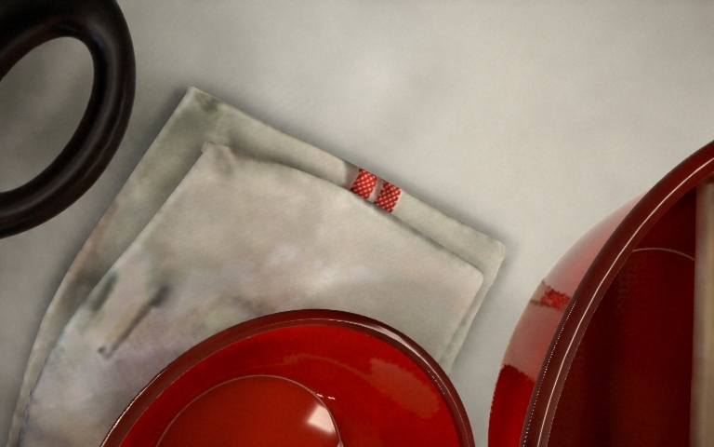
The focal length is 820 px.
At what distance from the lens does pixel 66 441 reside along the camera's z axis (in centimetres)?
31.4

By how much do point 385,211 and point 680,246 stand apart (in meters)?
0.144

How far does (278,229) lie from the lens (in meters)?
0.331

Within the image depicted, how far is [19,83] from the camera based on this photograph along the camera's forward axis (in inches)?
11.80

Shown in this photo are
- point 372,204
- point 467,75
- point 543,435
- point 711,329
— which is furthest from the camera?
point 467,75

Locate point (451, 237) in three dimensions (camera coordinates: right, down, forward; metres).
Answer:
(0.044, 0.006, 0.380)

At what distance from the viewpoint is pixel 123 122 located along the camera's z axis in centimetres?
20.7

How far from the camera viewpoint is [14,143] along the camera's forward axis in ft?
0.987

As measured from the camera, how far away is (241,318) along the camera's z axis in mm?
339

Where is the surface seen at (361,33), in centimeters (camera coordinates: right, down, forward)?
(0.2, -8.3, 36.1)

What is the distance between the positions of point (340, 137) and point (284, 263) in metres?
0.063

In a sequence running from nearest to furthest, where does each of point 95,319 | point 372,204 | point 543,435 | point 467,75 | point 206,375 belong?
point 543,435
point 95,319
point 206,375
point 372,204
point 467,75

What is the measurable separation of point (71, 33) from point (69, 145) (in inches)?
1.10

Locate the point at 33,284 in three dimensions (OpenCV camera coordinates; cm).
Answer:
(-12.1, 2.3, 30.8)

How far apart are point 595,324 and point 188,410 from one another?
0.178 meters

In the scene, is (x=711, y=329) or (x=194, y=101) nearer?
(x=711, y=329)

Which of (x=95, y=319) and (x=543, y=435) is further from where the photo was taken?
(x=95, y=319)

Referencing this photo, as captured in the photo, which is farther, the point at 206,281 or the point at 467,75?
the point at 467,75

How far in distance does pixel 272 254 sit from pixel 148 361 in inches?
2.53

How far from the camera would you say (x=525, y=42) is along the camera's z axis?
40.2 centimetres

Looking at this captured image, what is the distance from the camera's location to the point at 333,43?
0.355 m

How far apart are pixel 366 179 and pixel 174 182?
84mm

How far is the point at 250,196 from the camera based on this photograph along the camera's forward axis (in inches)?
12.65
